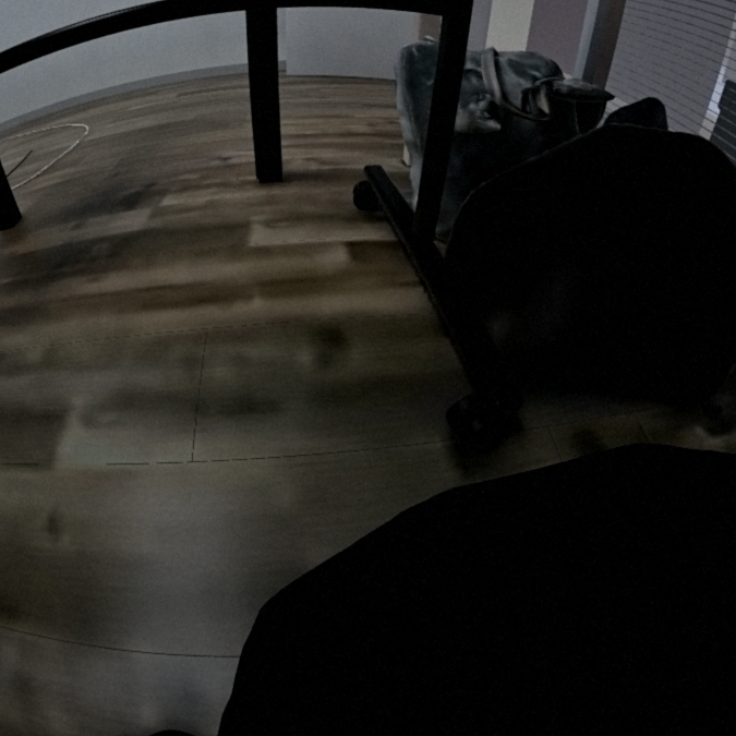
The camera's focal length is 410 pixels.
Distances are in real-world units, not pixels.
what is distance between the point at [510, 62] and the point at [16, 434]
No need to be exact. Roughly 88 cm.
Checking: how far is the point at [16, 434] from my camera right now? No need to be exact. That's 38 cm.
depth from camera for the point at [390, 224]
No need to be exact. That's 72 cm.
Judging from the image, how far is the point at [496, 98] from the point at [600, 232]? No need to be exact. Roughly 21 cm in a straight line.
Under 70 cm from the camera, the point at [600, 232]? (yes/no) Yes
